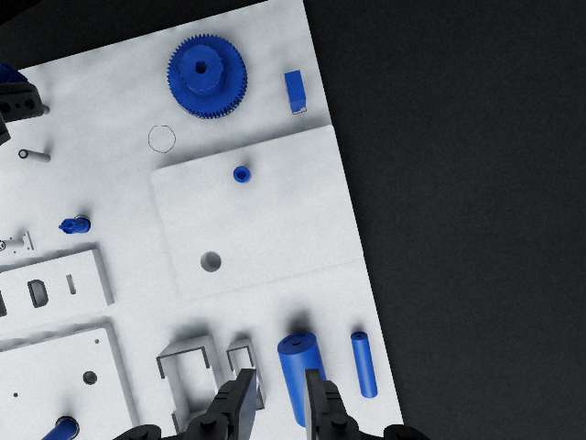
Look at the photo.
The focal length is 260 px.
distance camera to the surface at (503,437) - 231 mm
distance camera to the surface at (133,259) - 224 mm
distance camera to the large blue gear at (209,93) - 202 mm
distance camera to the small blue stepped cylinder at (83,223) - 218 mm
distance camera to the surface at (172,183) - 207 mm
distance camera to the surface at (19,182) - 223 mm
